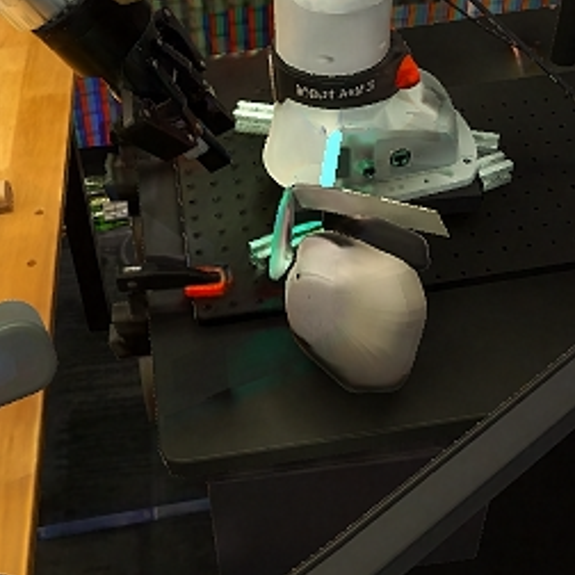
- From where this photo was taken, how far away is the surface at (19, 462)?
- 0.901 m
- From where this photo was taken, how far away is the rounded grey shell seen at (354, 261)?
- 0.804 m
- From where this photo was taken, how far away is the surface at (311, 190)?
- 0.815 m
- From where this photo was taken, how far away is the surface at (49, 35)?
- 0.662 m
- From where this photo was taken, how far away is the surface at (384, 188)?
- 0.996 m
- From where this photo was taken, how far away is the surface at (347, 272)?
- 0.801 m
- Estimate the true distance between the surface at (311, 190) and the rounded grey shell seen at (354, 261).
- 0.069 m
